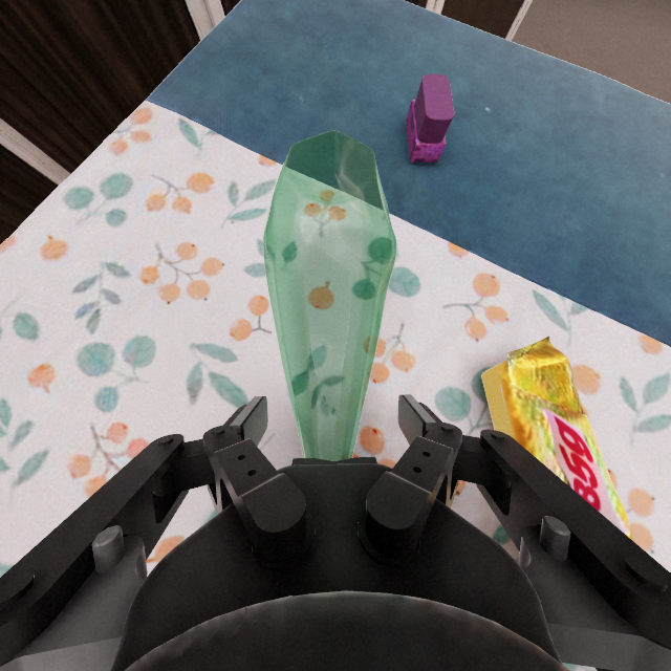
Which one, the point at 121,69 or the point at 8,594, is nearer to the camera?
the point at 8,594

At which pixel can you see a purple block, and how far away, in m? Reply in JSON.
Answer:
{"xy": [434, 93], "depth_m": 0.217}

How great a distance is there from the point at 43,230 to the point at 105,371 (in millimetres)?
171

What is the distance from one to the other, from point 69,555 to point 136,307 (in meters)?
0.220

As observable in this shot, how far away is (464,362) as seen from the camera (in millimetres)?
204

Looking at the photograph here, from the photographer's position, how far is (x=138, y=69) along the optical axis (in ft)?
1.320

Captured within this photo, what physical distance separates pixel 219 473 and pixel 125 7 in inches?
26.65

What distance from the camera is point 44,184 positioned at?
534mm

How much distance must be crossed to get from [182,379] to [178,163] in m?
0.238

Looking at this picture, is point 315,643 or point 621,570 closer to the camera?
point 315,643

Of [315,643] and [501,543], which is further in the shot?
[501,543]

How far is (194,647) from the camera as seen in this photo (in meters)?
0.021

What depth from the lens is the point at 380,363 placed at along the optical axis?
0.202 meters

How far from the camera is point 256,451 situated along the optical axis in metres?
0.075

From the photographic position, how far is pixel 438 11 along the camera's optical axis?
0.517 meters

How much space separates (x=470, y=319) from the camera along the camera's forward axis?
21.2 cm

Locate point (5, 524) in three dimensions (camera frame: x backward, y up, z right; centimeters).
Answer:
(-17.1, -14.8, -25.8)

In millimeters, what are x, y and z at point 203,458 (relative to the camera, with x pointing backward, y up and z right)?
(-89, -50, -54)
